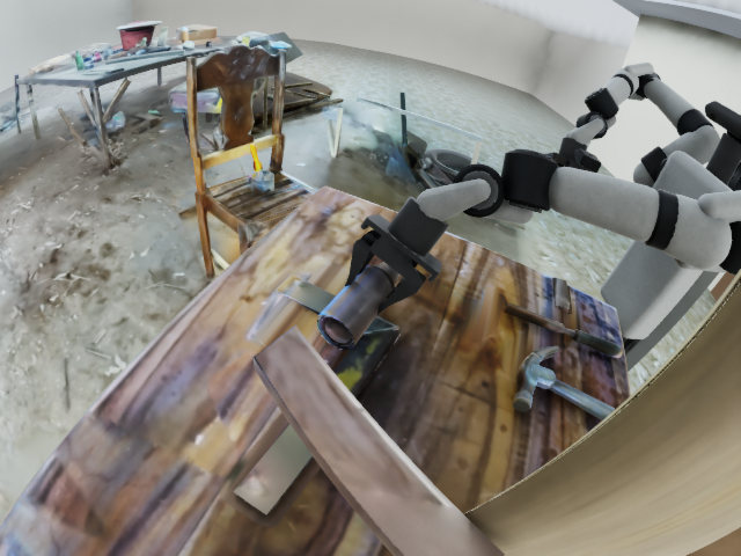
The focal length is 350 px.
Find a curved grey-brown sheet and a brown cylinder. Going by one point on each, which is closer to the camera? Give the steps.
Curved grey-brown sheet: at (558, 290), depth ≈ 61.5 cm
Brown cylinder: at (344, 314), depth ≈ 38.2 cm
Depths: 38.2 < 61.5
Closer: brown cylinder
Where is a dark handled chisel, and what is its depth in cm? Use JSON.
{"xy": [617, 349], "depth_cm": 50.0}
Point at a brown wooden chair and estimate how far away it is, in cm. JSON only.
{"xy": [230, 195], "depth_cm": 119.7}
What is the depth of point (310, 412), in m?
0.26
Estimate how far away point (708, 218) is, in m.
0.23
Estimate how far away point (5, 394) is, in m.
0.78
